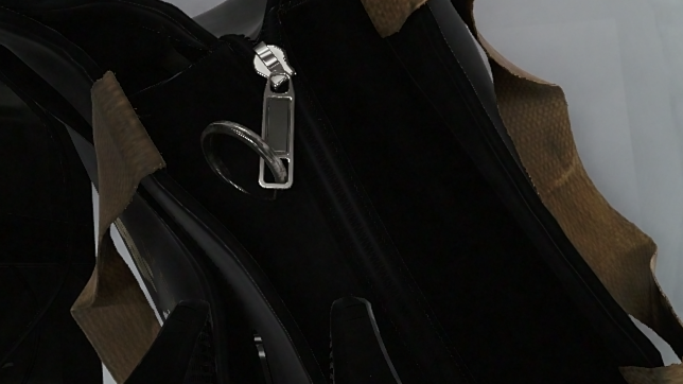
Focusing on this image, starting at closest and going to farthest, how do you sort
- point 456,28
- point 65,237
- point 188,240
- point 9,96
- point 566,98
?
point 188,240
point 456,28
point 566,98
point 65,237
point 9,96

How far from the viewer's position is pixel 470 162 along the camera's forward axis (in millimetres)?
218

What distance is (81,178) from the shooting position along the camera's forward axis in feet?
3.20

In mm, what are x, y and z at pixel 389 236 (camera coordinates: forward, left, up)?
(194, -11, -10)

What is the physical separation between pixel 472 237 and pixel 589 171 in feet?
0.64

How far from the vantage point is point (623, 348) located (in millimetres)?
203

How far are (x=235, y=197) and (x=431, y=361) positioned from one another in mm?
62

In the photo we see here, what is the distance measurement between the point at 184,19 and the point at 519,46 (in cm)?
22.2

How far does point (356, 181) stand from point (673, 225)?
23.6cm

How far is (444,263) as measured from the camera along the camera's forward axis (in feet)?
0.64

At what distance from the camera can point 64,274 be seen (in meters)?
0.44

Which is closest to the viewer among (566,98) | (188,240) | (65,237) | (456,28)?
(188,240)

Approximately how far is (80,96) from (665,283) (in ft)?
0.91

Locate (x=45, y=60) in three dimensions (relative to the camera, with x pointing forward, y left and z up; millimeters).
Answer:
(213, 77, 34)

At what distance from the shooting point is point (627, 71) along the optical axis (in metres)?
0.39

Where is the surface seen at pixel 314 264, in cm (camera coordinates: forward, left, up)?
(19.9, 0.6, -1.7)

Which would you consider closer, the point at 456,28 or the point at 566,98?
the point at 456,28

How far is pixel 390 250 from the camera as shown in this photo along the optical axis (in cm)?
19.5

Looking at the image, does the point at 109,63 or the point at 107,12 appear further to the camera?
the point at 109,63

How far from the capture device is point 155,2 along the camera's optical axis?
0.20 metres

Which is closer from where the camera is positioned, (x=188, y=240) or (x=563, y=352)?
(x=563, y=352)

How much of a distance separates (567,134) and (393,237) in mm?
163

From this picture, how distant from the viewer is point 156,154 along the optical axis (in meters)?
0.19
